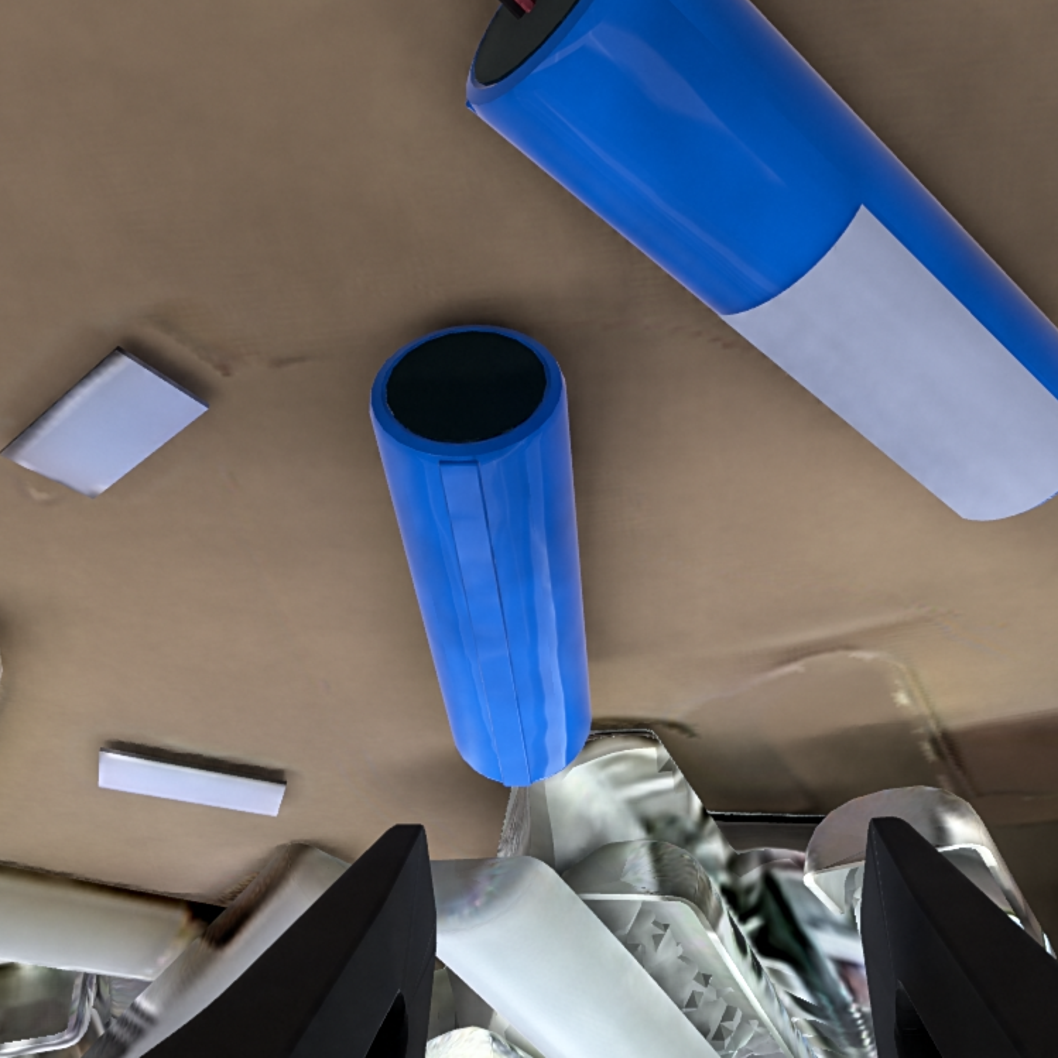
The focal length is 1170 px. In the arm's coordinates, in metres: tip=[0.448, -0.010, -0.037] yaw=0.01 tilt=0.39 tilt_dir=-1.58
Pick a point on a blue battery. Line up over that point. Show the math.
Blue battery: at (435, 423)
Going straight down, the gripper lands at: (643, 419)
Error right in the image ≈ -0.022 m
Error up in the image ≈ 0.017 m
Image right, in the arm's axes = (cos(yaw), sin(yaw)) = (cos(0.01), sin(0.01)) = (1.000, 0.010)
Image up, in the arm's axes = (-sin(yaw), cos(yaw)) = (-0.010, 1.000)
Move = error right × image right + error up × image up = -0.022 × (1.000, 0.010) + 0.017 × (-0.010, 1.000) = (-0.022, 0.017) m
New position = tip + move = (0.448, -0.010) + (-0.022, 0.017) = (0.426, 0.007) m
Length of the move = √((-0.022)² + 0.017²) = 0.028 m
Lined up before the move (within 0.02 m)? 0.028 ≥ 0.02, so no
